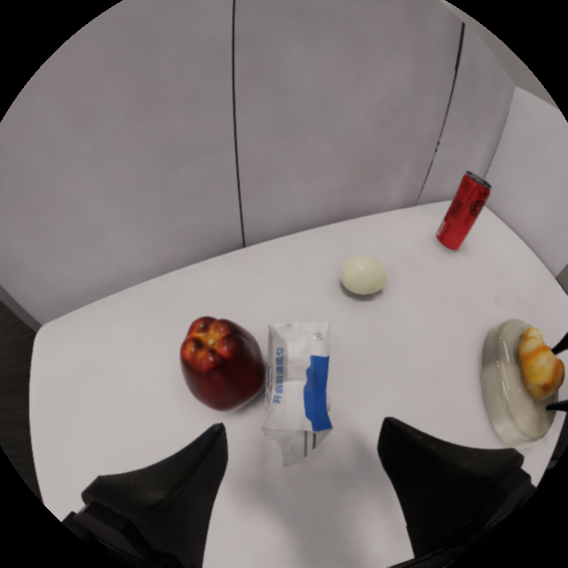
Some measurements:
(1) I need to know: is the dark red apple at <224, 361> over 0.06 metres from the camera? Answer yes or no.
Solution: Yes.
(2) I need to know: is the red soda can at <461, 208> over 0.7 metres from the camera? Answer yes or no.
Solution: No.
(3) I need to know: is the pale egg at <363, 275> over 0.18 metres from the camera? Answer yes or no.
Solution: Yes.
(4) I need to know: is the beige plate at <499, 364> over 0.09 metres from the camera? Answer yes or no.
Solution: Yes.
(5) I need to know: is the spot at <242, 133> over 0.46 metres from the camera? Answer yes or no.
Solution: No.
